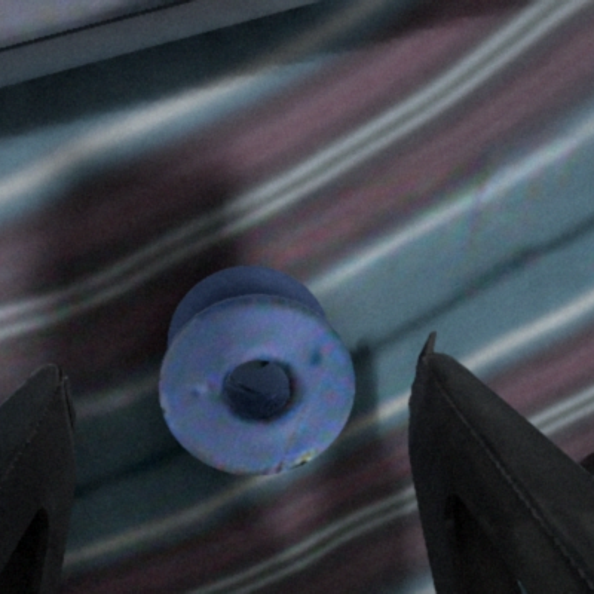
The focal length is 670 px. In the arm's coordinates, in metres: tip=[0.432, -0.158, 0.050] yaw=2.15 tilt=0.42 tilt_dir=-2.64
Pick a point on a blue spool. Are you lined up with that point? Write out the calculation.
Blue spool: at (311, 352)
Spot straight below the gripper: (236, 332)
Error right in the picture ≈ 0.011 m
Error up in the picture ≈ 0.004 m
Picture right, in the arm's axes = (cos(yaw), sin(yaw)) = (cos(2.15), sin(2.15)) = (-0.547, 0.837)
Picture up, in the arm's axes = (-sin(yaw), cos(yaw)) = (-0.837, -0.547)
Move = error right * picture right + error up * picture up = 0.011 * (-0.547, 0.837) + 0.004 * (-0.837, -0.547) = (-0.009, 0.007) m
New position = tip + move = (0.432, -0.158) + (-0.009, 0.007) = (0.423, -0.151) m
Distance to move = sqrt((-0.009)^2 + 0.007^2) = 0.011 m
Lined up (within 0.02 m)? 0.011 < 0.02, so yes
